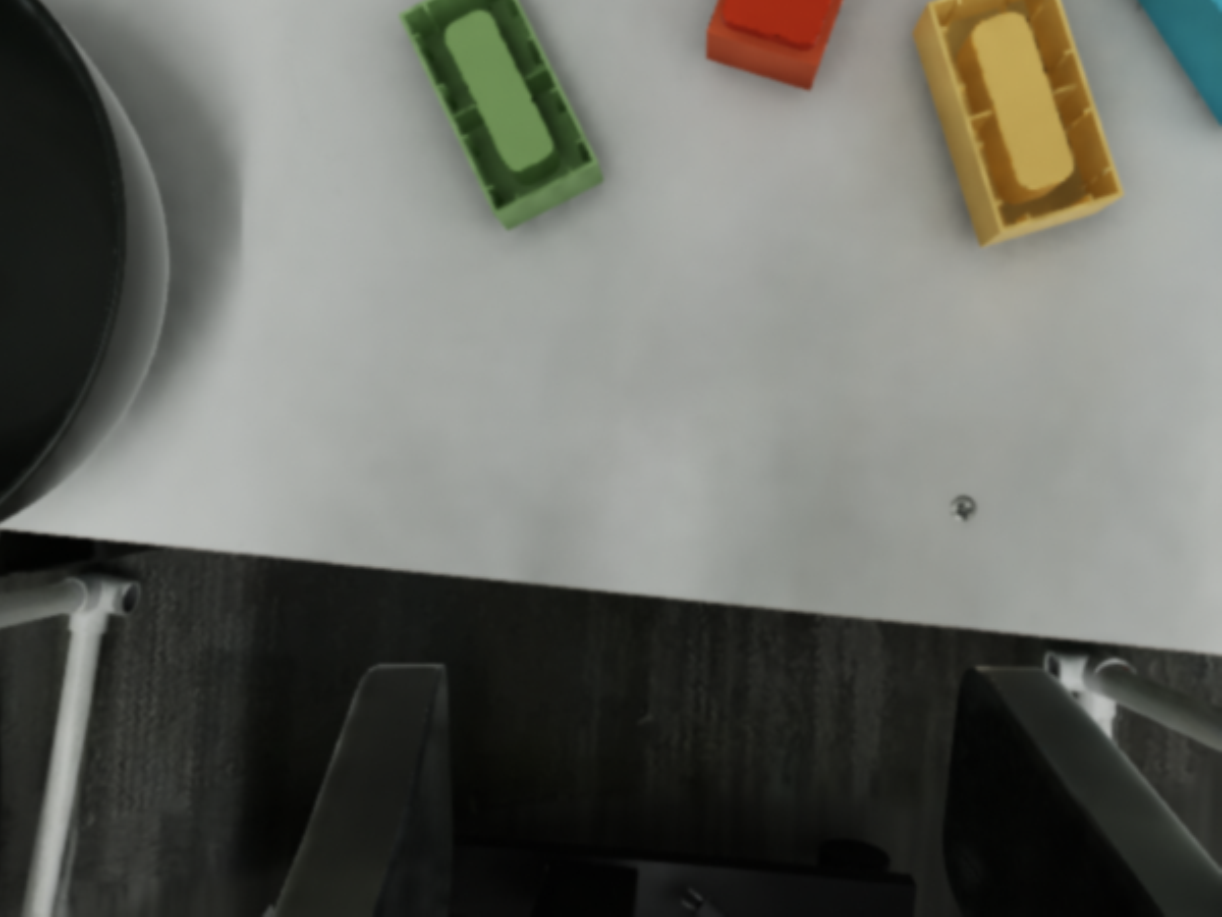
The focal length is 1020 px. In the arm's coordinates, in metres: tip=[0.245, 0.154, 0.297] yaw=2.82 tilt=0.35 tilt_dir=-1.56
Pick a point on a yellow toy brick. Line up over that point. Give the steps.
Yellow toy brick: at (1007, 172)
Going straight down, the gripper lands at: (696, 551)
Offset right in the picture: about 0.082 m
Offset up in the picture: about 0.102 m
Picture right, in the arm's axes = (cos(yaw), sin(yaw)) = (cos(2.82), sin(2.82)) = (-0.949, 0.316)
Picture up, in the arm's axes = (-sin(yaw), cos(yaw)) = (-0.316, -0.949)
Move = offset right * picture right + offset up * picture up = 0.082 * (-0.949, 0.316) + 0.102 * (-0.316, -0.949) = (-0.110, -0.071) m
Target = tip + move = (0.245, 0.154) + (-0.110, -0.071) = (0.135, 0.083) m
Length of the move = sqrt((-0.110)^2 + (-0.071)^2) = 0.131 m
Already lined up (within 0.02 m)? 0.131 >= 0.02, so no
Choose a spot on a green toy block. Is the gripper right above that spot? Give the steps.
Green toy block: at (475, 41)
Going straight down, the gripper lands at: (696, 551)
Offset right in the picture: about -0.061 m
Offset up in the picture: about 0.142 m
Picture right, in the arm's axes = (cos(yaw), sin(yaw)) = (cos(2.82), sin(2.82)) = (-0.949, 0.316)
Picture up, in the arm's axes = (-sin(yaw), cos(yaw)) = (-0.316, -0.949)
Move = offset right * picture right + offset up * picture up = -0.061 * (-0.949, 0.316) + 0.142 * (-0.316, -0.949) = (0.013, -0.154) m
Target = tip + move = (0.245, 0.154) + (0.013, -0.154) = (0.258, 0.000) m
Length of the move = sqrt(0.013^2 + (-0.154)^2) = 0.155 m
Lined up (within 0.02 m)? 0.155 >= 0.02, so no
